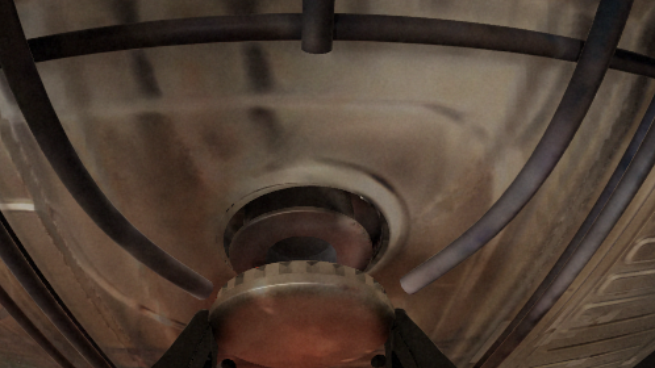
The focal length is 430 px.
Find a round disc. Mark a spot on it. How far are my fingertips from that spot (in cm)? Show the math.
Where the fingertips would meet: at (301, 322), depth ≈ 13.6 cm
Round disc: at (346, 309), depth ≈ 11.5 cm
Ahead = object depth - fingertip depth = 11.5 - 13.6 = -2.1 cm
Right of the fingertips ≈ 1.2 cm
Down from the fingertips ≈ -0.9 cm
Total distance = √(ahead² + right² + down²) = √((-2.1)² + 1.2² + (-0.9)²) = 2.6 cm
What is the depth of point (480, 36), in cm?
6.3
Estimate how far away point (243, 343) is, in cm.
12.9
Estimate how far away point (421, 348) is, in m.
0.106
